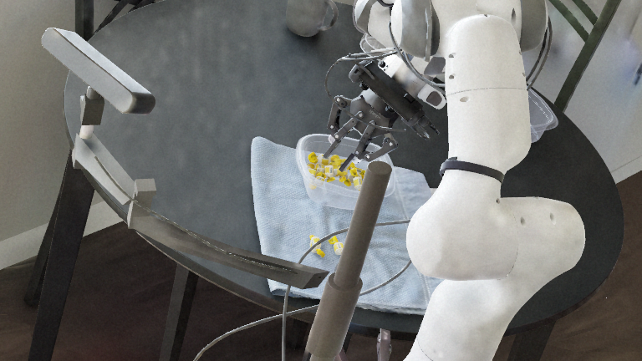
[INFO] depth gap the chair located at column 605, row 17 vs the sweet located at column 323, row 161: 0.98 meters
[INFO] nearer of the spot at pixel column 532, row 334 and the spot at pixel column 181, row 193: the spot at pixel column 181, row 193
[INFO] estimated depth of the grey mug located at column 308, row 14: 3.44 meters
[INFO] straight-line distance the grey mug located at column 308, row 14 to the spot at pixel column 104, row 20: 0.41 meters
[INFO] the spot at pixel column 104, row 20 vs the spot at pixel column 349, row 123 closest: the spot at pixel column 349, row 123
